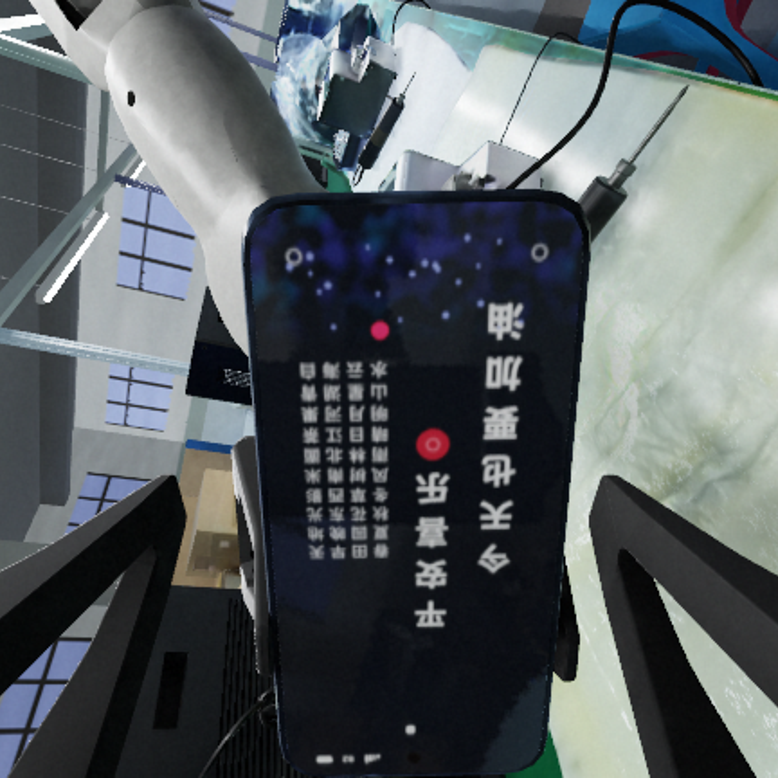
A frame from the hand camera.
Test item: indicate whether pixel (x=323, y=330) is located left or right of the gripper.
Left
How far from the tips of my gripper is the black corded electric screwdriver at pixel (x=598, y=199)?
41.0 centimetres
By how much should the gripper move forward to bring its tips level with pixel (x=541, y=260)?
2.7 centimetres
What's the lateral misalignment of pixel (x=528, y=220) relative to the jaws?
2.9 centimetres right
What's the depth of pixel (x=323, y=330) in this frame?
11.7 centimetres
If the jaws kept going straight ahead, would they pass within 2 centimetres of pixel (x=541, y=260)?
No
